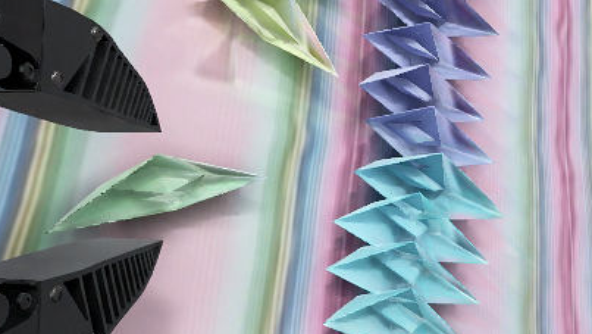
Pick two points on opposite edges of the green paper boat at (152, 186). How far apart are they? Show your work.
Real size ≈ 2.3 cm
Opposite edges: (147, 159), (157, 213)
Size in the image = √((157 - 147)² + (213 - 159)²) = 55 px
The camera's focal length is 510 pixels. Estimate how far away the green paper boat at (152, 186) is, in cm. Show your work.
Depth = focal length · real size / size in the image = 510 · 2.3 / 55 = 21.3 cm
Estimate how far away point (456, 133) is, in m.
0.283
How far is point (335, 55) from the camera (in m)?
0.279
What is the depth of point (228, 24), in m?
0.258
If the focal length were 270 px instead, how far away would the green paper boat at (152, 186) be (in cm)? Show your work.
Depth = focal length · real size / size in the image = 270 · 2.3 / 55 = 11.3 cm
